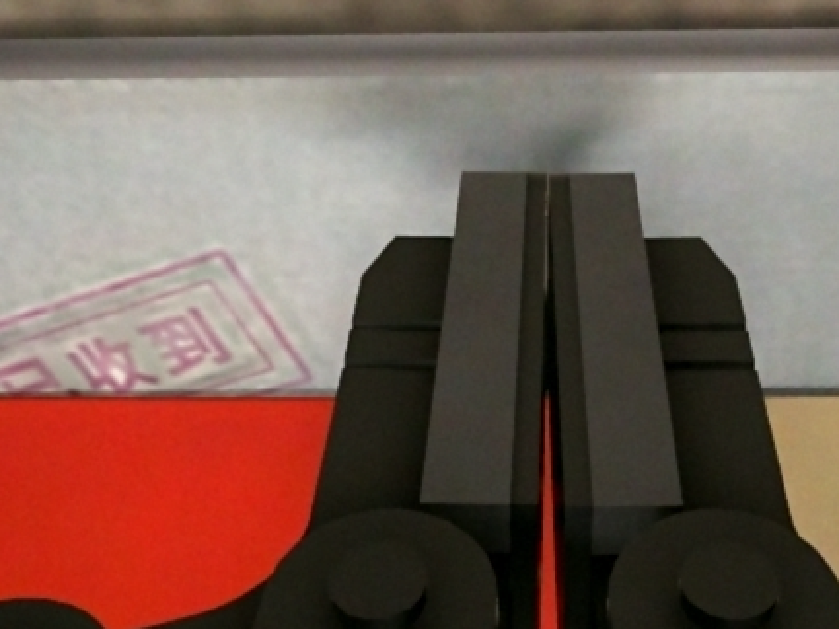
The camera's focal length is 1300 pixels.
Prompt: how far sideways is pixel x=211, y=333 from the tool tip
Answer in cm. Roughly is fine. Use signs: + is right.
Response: -3

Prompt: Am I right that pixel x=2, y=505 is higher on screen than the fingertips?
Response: no

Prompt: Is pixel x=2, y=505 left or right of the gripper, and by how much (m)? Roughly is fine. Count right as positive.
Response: -0.06

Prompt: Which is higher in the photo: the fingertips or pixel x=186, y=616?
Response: the fingertips

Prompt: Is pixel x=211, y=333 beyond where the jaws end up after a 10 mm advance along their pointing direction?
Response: yes

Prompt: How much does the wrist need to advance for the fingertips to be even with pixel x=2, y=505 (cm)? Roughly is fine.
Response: 2

